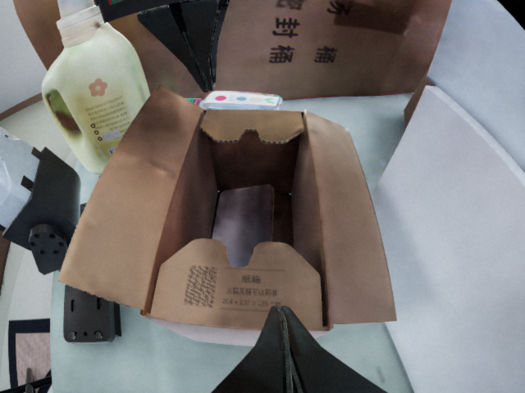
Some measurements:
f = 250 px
How far are the fingers' ends from the small brown cardboard box at <168, 254>?
around 10.7 centimeters

How far are the fingers' ends from the spot at pixel <115, 91>?
around 31.7 centimeters

How far are the fingers' ends from the spot at pixel <490, 103>?
around 17.7 centimeters

How far are the fingers' ends from the spot at pixel <293, 169>?
around 24.3 centimeters

